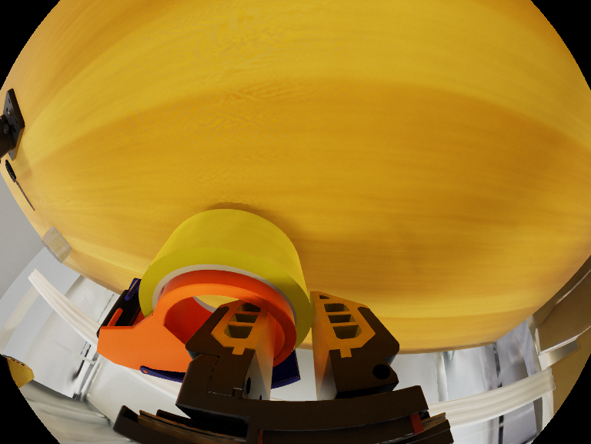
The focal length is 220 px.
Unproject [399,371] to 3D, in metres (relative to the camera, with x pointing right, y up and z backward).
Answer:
(0.407, -0.589, -0.672)

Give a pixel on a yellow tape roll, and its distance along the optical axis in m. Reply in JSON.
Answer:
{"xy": [232, 242], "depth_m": 0.096}

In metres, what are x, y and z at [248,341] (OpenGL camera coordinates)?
(-0.017, -0.042, -0.070)

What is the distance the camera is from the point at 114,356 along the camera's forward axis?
0.10 m

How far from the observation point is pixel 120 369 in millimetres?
630

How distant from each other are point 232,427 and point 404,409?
0.05 m

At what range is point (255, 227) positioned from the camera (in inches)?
4.61

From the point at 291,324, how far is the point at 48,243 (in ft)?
1.87

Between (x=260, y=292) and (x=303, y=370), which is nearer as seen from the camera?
(x=260, y=292)

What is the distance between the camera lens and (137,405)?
1.703ft

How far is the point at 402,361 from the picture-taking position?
0.70 metres

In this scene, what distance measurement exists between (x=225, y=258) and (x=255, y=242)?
1.8 centimetres

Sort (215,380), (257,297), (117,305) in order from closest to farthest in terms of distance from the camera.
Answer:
1. (215,380)
2. (257,297)
3. (117,305)

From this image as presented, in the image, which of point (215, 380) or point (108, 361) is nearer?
point (215, 380)

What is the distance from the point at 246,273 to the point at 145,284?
5.6 cm

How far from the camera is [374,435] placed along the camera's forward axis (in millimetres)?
34

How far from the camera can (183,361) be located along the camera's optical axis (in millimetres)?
102

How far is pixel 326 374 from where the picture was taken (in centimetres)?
6.7
